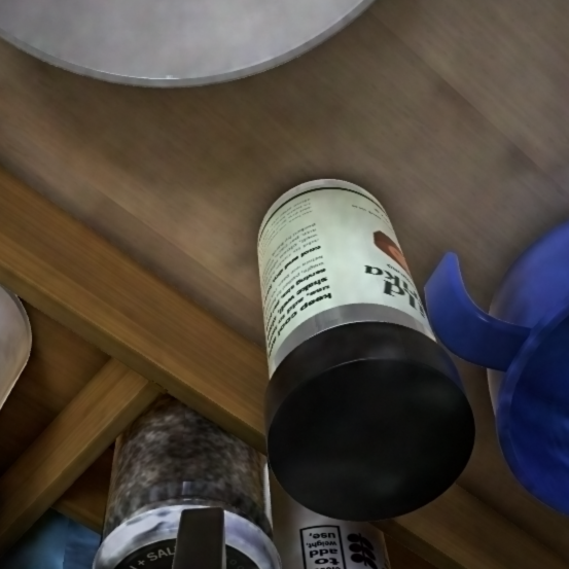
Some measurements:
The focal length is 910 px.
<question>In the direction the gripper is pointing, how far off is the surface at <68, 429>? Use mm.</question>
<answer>150</answer>
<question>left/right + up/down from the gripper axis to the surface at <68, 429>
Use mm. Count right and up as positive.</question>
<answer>-89, -34</answer>
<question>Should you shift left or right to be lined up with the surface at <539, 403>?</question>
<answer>right</answer>
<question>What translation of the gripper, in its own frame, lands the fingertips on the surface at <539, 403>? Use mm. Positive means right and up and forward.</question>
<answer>84, -34, 177</answer>
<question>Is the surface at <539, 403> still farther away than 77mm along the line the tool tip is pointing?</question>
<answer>Yes</answer>
